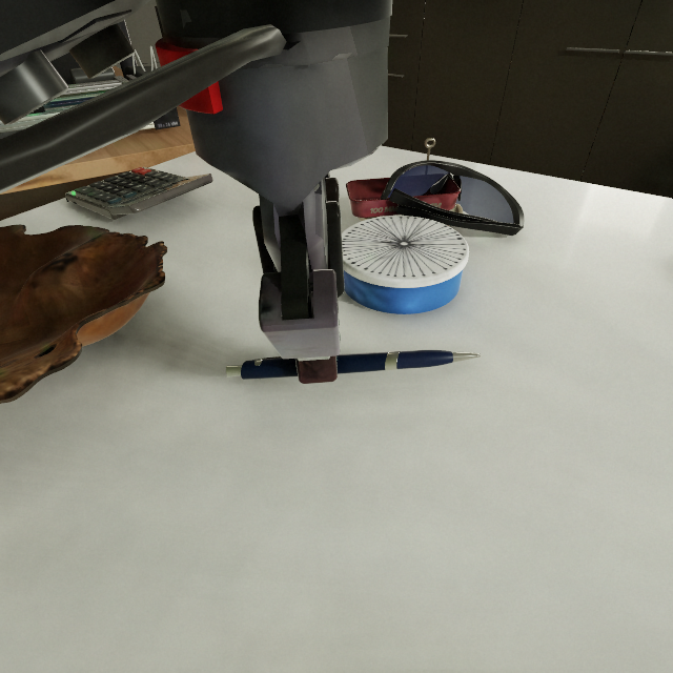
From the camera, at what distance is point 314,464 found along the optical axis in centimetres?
23.0

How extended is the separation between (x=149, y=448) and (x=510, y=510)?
18.8 centimetres

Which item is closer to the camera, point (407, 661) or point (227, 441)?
point (407, 661)

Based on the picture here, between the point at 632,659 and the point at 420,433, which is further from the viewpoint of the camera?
the point at 420,433

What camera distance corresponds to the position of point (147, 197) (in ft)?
1.435

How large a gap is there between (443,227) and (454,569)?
25.7cm

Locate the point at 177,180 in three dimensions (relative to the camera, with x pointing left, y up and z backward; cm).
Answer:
(18.2, 17.8, -50.2)

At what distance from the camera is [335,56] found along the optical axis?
127 millimetres

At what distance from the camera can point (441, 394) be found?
10.42 inches

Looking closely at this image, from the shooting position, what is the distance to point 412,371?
0.280 m

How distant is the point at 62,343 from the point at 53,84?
145 mm

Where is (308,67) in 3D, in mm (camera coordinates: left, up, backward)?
(8, 77, -127)

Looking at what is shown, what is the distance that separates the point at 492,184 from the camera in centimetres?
40.4

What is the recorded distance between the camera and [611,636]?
168 millimetres

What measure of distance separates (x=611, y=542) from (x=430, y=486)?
81 mm

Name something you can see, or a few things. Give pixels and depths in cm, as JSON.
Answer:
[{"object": "blue tape roll", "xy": [393, 297], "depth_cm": 31.6}, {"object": "calculator", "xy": [153, 182], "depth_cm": 49.6}, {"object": "black sunglasses", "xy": [482, 190], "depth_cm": 41.7}, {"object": "dark blue pen", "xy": [390, 362], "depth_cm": 24.8}]

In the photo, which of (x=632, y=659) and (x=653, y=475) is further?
(x=653, y=475)

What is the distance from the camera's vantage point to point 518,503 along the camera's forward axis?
0.691 feet
